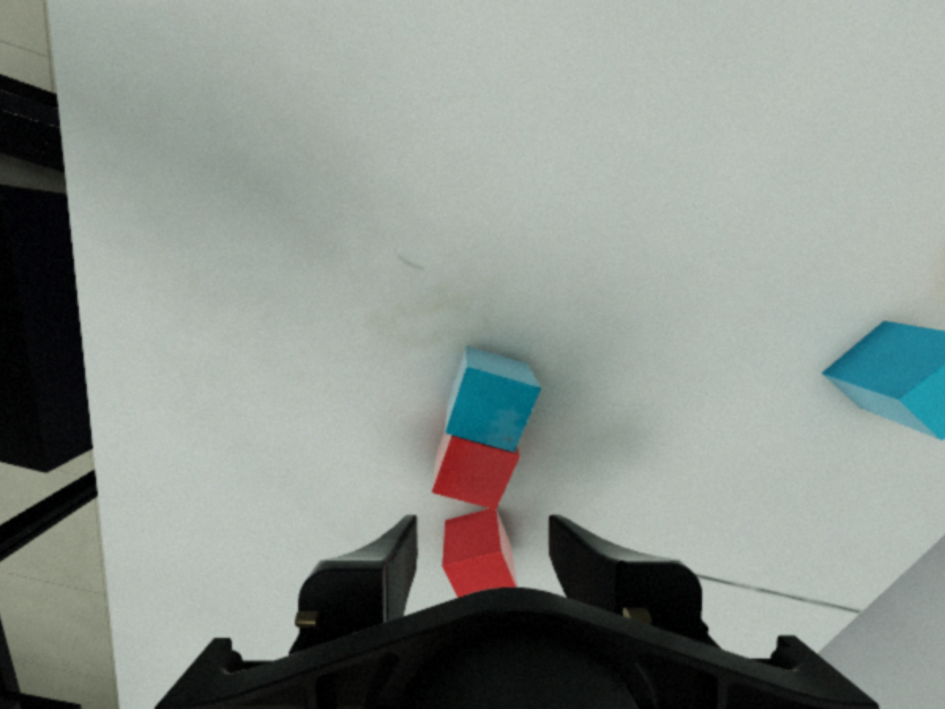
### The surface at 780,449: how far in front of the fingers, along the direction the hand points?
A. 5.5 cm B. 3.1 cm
A. 5.5 cm

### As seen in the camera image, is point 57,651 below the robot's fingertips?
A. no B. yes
B. yes

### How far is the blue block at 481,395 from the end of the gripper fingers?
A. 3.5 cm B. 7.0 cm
B. 7.0 cm

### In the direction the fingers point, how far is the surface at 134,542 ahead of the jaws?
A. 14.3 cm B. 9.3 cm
B. 9.3 cm

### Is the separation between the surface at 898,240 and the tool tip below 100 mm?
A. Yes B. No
B. No

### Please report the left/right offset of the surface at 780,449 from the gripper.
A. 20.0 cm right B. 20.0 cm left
A. 20.0 cm right

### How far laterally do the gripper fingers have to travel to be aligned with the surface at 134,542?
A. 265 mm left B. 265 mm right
A. 265 mm left

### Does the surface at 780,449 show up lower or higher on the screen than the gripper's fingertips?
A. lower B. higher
B. higher

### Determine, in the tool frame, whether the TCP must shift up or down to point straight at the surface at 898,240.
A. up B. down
A. up

